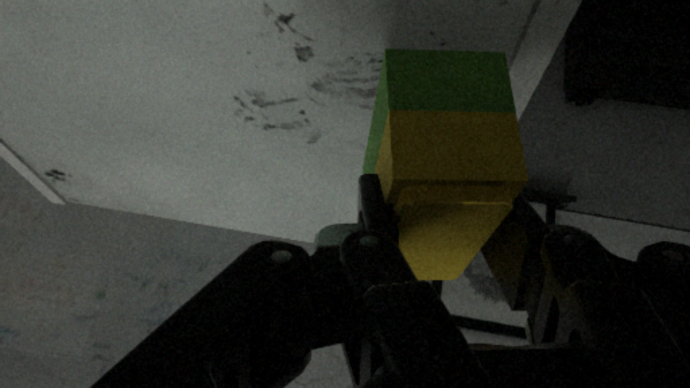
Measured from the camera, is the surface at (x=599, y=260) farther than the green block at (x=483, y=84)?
No.

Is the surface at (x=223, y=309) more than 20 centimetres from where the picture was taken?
No.

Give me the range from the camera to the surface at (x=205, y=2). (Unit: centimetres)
21.3 centimetres.

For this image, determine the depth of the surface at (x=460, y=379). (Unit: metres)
0.076 metres.

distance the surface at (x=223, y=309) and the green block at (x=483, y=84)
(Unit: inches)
3.4 inches.

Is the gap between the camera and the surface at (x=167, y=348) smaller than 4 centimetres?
No.

